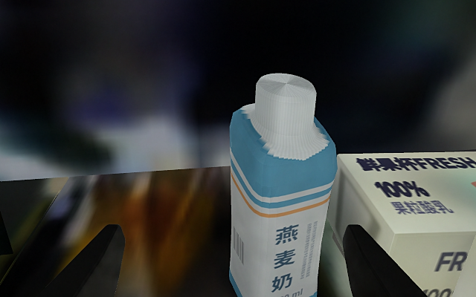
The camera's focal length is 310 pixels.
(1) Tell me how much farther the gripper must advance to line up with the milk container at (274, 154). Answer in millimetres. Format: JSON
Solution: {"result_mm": 50}
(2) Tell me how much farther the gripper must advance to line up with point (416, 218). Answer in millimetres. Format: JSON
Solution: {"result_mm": 23}
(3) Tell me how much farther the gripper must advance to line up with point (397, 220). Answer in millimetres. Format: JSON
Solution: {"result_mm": 22}
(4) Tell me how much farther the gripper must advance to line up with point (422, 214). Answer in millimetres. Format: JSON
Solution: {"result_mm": 26}
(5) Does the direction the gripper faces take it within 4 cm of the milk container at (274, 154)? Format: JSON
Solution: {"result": true}
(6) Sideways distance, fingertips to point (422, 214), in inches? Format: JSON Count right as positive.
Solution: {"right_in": 3.4}
